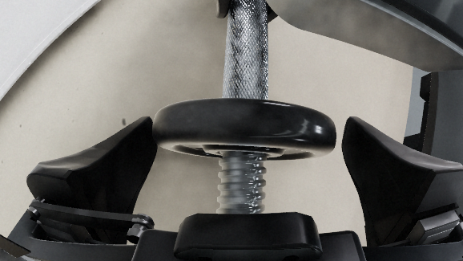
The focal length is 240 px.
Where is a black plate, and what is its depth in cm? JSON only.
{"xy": [172, 127], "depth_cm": 8.9}
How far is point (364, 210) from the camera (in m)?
0.095
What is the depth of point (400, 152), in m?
0.079
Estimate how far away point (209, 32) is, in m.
0.193
